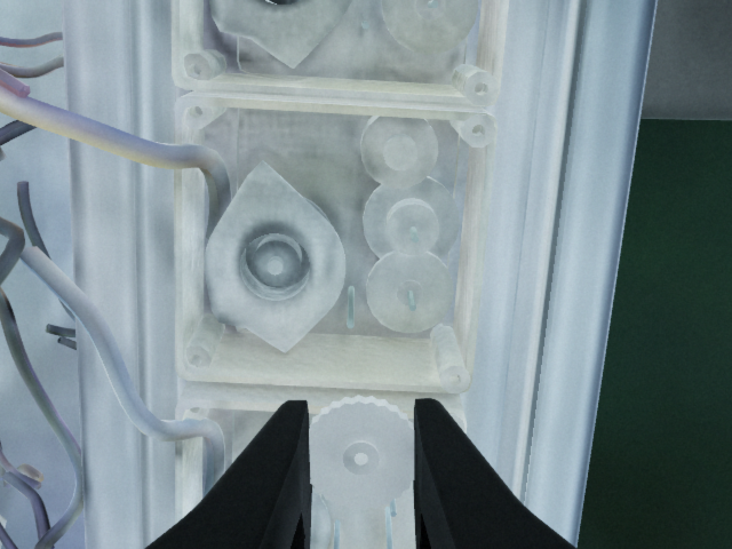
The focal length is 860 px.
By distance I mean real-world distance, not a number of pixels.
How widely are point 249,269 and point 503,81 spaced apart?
0.058 meters

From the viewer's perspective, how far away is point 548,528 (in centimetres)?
7.4

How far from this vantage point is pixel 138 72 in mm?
166

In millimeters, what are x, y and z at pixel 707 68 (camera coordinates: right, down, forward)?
(351, -212, 880)

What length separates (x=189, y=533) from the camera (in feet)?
0.242

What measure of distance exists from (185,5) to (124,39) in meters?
0.023

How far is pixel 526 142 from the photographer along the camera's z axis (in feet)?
0.527

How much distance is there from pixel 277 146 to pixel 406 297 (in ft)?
0.123

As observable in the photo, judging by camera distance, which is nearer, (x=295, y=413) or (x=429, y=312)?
(x=295, y=413)

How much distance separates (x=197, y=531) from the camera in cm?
7.4

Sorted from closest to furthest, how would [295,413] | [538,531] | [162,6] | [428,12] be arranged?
[538,531] < [295,413] < [428,12] < [162,6]

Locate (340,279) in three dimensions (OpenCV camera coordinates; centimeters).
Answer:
(-0.5, 0.1, 15.2)

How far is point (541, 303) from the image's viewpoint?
18.0 centimetres

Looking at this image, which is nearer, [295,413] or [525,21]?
[295,413]

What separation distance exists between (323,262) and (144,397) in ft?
0.197

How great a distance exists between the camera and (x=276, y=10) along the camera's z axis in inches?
5.47

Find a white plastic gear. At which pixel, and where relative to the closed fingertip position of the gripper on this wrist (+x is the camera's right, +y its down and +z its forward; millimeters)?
[357,462], offset (-1, 3, -2)

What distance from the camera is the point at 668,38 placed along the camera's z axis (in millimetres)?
871
